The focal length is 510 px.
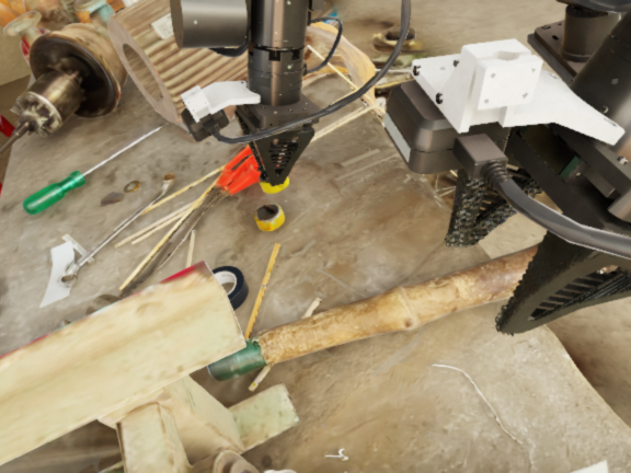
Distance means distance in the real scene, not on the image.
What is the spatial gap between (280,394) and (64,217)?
1.797 feet

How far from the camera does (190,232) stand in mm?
662

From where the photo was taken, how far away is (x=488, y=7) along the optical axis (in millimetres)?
1522

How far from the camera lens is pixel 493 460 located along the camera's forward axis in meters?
0.377

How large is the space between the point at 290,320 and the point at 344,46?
65.4cm

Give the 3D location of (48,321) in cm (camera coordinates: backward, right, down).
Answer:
(-60.7, -32.7, 10.4)

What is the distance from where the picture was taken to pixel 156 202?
2.407 ft

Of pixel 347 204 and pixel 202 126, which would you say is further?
pixel 347 204

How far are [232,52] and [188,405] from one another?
14.27 inches

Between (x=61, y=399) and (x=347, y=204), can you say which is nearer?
(x=61, y=399)

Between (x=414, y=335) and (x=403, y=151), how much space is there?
0.291 metres

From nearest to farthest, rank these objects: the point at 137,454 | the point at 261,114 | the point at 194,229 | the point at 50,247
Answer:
the point at 137,454
the point at 261,114
the point at 194,229
the point at 50,247

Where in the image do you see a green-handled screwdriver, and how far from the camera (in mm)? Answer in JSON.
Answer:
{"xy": [61, 187], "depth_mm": 793}

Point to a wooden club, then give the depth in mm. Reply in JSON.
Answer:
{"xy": [312, 333], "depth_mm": 454}

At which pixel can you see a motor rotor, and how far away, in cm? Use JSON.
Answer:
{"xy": [79, 77], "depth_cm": 92.1}

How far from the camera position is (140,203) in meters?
0.742

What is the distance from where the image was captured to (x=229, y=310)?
25.2 cm

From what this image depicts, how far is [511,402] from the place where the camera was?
0.403 metres

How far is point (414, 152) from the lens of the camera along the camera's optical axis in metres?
0.204

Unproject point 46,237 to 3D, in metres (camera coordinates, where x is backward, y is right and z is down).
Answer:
(-0.739, -0.401, 0.001)

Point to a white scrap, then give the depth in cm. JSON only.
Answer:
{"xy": [55, 285], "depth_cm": 64.9}
